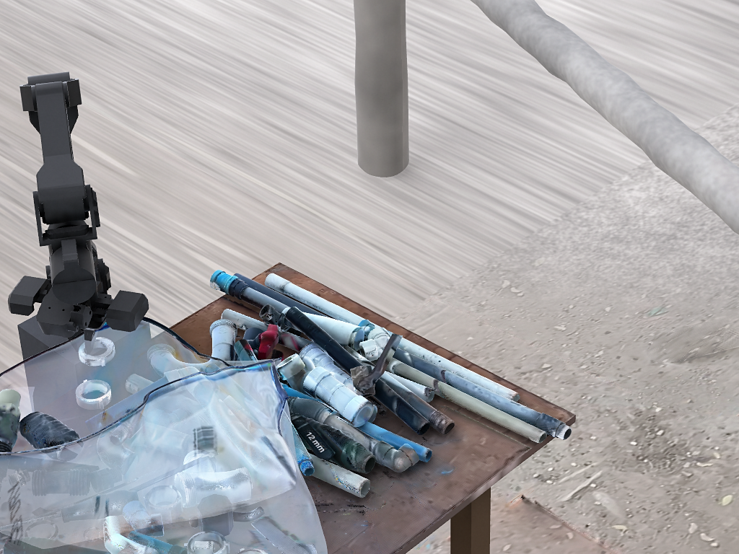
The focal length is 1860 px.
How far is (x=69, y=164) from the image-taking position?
246.9 cm

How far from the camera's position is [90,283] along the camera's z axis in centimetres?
242.0

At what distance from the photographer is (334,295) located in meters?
2.825

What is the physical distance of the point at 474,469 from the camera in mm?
2493

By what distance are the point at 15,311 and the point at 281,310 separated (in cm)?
40.9

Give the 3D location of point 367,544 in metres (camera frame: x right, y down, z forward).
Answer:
(-0.002, 0.342, 2.383)

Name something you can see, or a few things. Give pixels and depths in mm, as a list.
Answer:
- black pipe (335, 348): 2628 mm
- long pale greenish pipe (487, 413): 2568 mm
- white pipe coupling (348, 400): 2531 mm

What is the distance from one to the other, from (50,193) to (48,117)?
5.56 inches

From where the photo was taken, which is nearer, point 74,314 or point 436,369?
point 74,314

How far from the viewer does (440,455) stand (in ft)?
8.265

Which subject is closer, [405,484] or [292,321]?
[405,484]

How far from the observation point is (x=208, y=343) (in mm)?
2735

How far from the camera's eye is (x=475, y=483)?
247.2 cm

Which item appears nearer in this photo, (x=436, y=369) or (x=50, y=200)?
(x=50, y=200)

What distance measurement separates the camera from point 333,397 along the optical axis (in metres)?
2.542

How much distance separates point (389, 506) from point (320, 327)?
1.126ft

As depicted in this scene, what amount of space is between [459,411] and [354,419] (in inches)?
6.41

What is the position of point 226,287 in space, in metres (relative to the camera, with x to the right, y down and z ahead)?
(-0.216, 0.016, 2.812)
